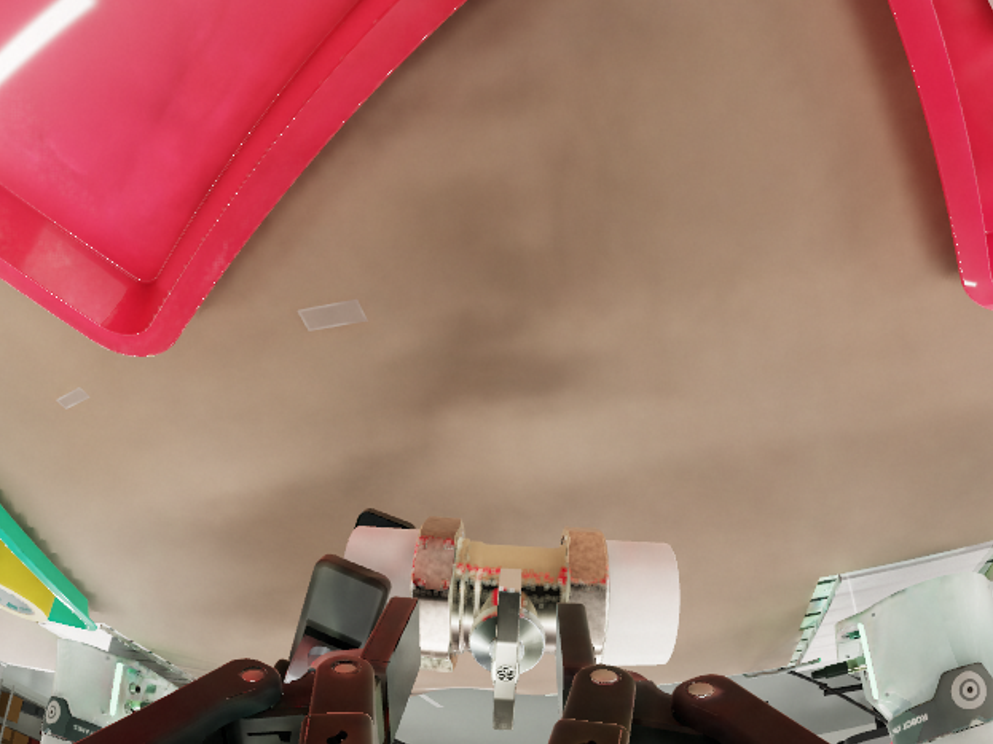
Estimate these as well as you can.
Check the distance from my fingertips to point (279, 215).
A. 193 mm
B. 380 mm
A
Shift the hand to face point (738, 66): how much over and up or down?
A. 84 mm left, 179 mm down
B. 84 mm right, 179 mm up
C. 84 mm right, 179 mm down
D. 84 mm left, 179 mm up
B
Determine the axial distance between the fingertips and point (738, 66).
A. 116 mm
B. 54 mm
B
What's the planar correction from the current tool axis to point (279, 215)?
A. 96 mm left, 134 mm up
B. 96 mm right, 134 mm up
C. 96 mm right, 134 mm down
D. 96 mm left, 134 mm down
A
